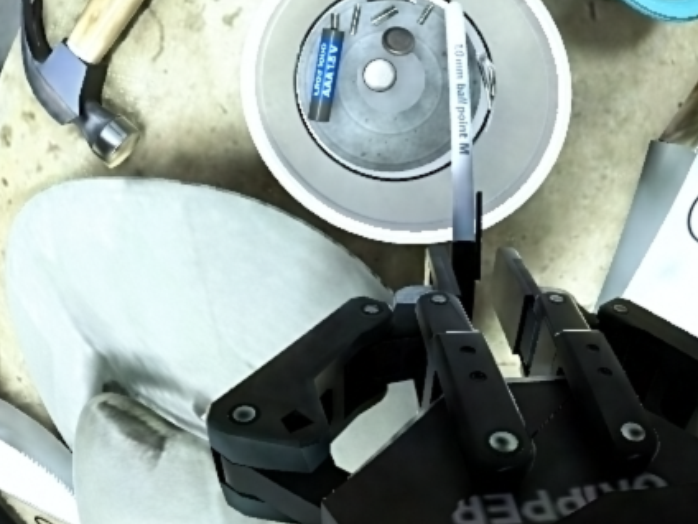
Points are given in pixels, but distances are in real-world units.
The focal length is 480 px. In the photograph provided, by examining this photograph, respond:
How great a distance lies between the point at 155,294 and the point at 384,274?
0.121 m

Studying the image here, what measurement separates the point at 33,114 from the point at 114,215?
0.116m

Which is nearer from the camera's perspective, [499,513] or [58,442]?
[499,513]

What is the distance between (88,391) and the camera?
287 mm

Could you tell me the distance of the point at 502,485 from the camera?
0.231ft

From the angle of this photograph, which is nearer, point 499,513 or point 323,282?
point 499,513

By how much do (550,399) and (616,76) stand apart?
192 millimetres

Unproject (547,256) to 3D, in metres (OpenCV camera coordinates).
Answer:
(0.110, -0.002, 0.251)

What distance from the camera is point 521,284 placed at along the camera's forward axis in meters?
0.139

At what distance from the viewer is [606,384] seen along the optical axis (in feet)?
0.279

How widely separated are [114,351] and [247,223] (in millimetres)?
147

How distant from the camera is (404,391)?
194mm

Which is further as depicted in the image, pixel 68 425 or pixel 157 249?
pixel 68 425

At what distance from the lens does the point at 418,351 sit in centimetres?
12.5

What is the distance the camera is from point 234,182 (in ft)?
0.799

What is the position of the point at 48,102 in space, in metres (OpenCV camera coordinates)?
(-0.159, -0.081, 0.210)

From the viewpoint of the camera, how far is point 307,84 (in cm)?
21.6

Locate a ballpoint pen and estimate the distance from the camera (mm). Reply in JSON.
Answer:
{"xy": [458, 102], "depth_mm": 181}
